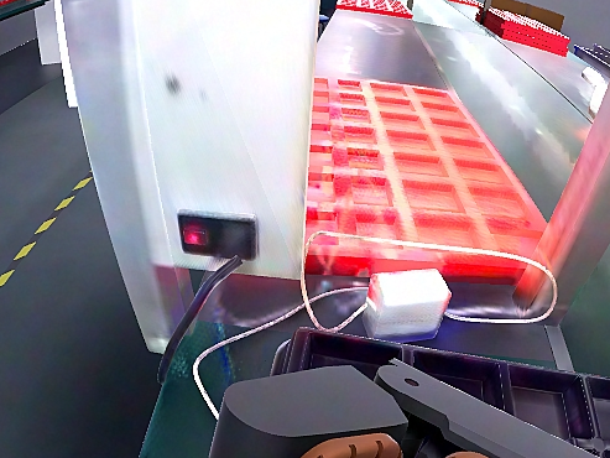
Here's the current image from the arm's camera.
1. How far away from the viewer does pixel column 381, row 373 sit? Don't use digits.
sixty-three millimetres
2. What distance separates the black power switch near column 202, row 224 from the camera? Don't use digits.
two hundred sixty-four millimetres
3. which is deeper pixel column 449, row 160 or pixel column 191, row 230
pixel column 449, row 160
4. Is the white charger near column 411, row 301 nearer the camera than pixel column 327, row 396, or is it the reverse?
pixel column 327, row 396
5. Please tell me the depth of pixel column 387, row 194 as seen from the camera. Don't use digits.
four hundred eighty-seven millimetres
6. What is the depth value of pixel column 337, row 115? Don't use digits.
six hundred fifty-two millimetres
7. What is the distance between pixel column 327, row 396 and the black power switch near column 202, row 224, measured point to point? Don't use digits.
two hundred twenty-two millimetres
